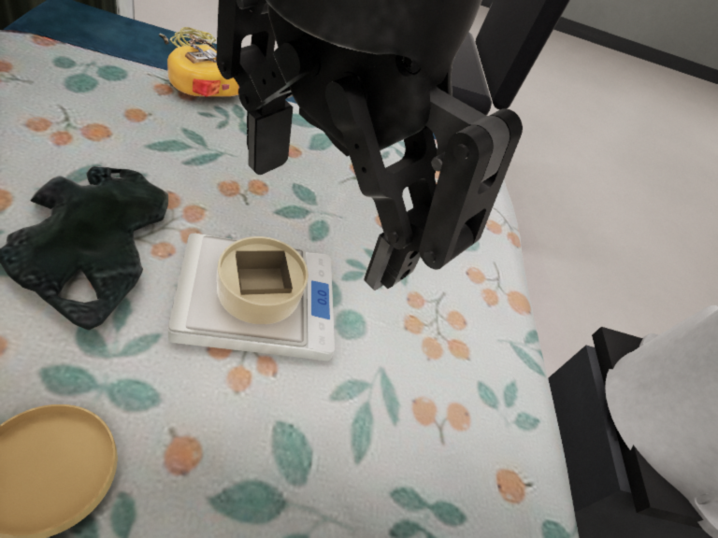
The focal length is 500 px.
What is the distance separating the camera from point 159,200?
0.415 metres

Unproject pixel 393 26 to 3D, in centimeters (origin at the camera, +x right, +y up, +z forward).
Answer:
(1.0, 6.8, 13.9)

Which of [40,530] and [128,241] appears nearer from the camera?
[40,530]

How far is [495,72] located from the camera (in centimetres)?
135.4

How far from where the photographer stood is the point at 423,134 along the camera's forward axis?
7.69 inches

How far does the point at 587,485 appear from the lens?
43.2cm

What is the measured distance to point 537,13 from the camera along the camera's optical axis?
117.2 centimetres

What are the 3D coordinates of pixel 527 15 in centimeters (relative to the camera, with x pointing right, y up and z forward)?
(41.5, 62.4, 122.2)

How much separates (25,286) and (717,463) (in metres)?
0.514

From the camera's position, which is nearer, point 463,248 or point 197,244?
point 463,248

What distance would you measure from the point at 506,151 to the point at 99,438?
293 mm

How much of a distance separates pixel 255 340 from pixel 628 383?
316 millimetres

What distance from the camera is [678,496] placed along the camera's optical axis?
38.7 cm

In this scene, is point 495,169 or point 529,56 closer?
point 495,169

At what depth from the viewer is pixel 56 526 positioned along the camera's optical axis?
267 millimetres

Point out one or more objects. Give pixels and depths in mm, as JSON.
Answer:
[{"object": "yellow tape measure", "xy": [187, 63], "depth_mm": 546}, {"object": "round tub", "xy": [263, 267], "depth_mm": 404}, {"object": "black crumpled cloth", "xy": [86, 214], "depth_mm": 402}, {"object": "digital scale", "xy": [287, 336], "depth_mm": 377}]

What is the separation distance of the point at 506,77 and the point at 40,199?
3.826 ft

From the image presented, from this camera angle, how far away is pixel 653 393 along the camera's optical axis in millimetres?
401
